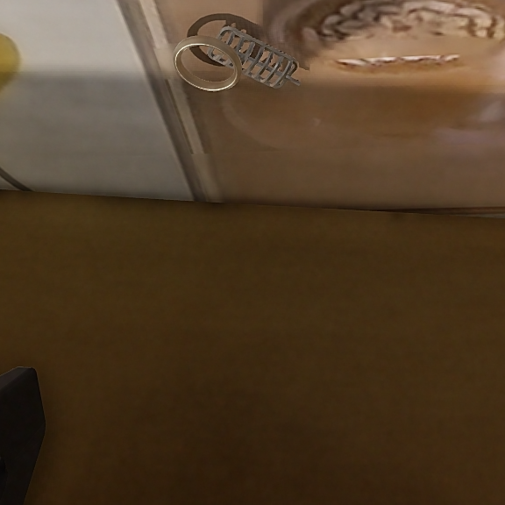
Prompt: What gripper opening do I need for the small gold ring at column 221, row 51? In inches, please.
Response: That'd be about 0.5 inches.

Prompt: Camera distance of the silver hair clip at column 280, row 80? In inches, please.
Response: 5.1 inches from the camera.

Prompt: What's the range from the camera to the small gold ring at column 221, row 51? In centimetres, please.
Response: It's roughly 12.1 centimetres from the lens.

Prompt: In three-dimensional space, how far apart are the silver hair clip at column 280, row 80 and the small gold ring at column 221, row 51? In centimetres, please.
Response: Estimated: 1.4 centimetres.

